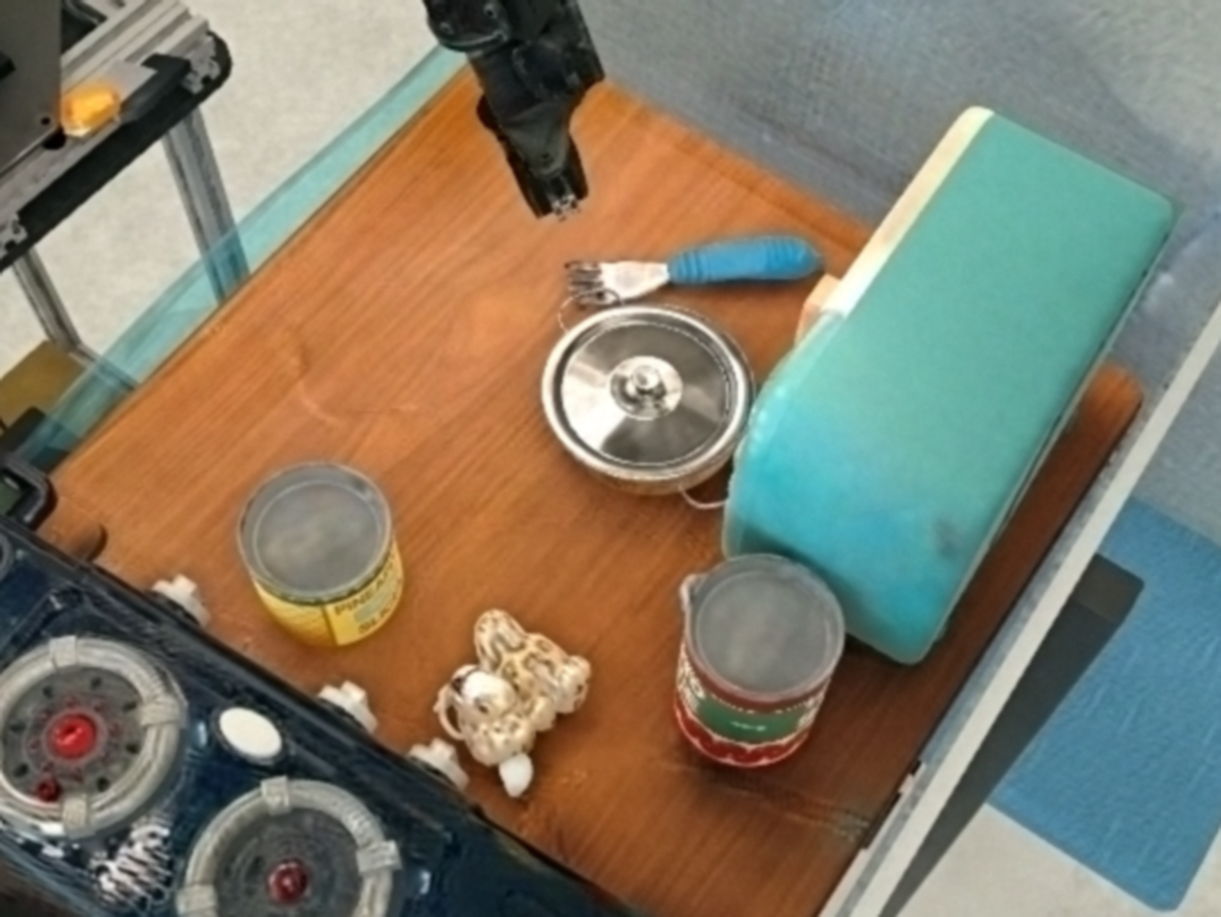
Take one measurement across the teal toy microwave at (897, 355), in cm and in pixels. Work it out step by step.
Actual size: about 11.8 cm
Edges: (803, 305), (1055, 439)
Size in the image = sqrt((1055 - 803)^2 + (439 - 305)^2) = 285 px
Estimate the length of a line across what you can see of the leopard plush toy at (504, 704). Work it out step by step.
Actual size: about 6.0 cm
Edges: (474, 756), (544, 637)
Size in the image = sqrt((544 - 474)^2 + (756 - 637)^2) = 138 px
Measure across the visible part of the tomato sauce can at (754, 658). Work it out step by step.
Actual size: about 6.4 cm
Edges: (681, 657), (837, 661)
Size in the image = sqrt((837 - 681)^2 + (661 - 657)^2) = 156 px
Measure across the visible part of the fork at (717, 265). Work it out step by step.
Actual size: about 12.7 cm
Edges: (570, 285), (814, 253)
Size in the image = sqrt((814 - 570)^2 + (285 - 253)^2) = 246 px
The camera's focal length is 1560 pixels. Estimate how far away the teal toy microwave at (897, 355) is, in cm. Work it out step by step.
Distance from the camera = focal length * actual size / size in the image = 1560 * 11.8 / 285 = 64.6 cm
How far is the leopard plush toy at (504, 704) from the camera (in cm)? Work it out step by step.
Distance from the camera = focal length * actual size / size in the image = 1560 * 6.0 / 138 = 67.8 cm
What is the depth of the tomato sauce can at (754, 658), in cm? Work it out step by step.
Distance from the camera = focal length * actual size / size in the image = 1560 * 6.4 / 156 = 64.0 cm
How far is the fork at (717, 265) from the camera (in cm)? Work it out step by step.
Distance from the camera = focal length * actual size / size in the image = 1560 * 12.7 / 246 = 80.5 cm
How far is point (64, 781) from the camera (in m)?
0.633
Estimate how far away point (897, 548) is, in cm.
60.9
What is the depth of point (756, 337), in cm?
79.8
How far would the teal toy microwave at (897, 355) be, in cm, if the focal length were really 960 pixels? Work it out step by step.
Distance from the camera = focal length * actual size / size in the image = 960 * 11.8 / 285 = 39.7 cm
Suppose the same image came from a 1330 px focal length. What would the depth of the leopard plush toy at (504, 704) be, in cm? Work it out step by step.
Distance from the camera = focal length * actual size / size in the image = 1330 * 6.0 / 138 = 57.8 cm
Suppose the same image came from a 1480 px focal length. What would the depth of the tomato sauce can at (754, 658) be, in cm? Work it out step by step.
Distance from the camera = focal length * actual size / size in the image = 1480 * 6.4 / 156 = 60.7 cm
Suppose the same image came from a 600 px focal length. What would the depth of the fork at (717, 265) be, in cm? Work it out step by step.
Distance from the camera = focal length * actual size / size in the image = 600 * 12.7 / 246 = 31.0 cm
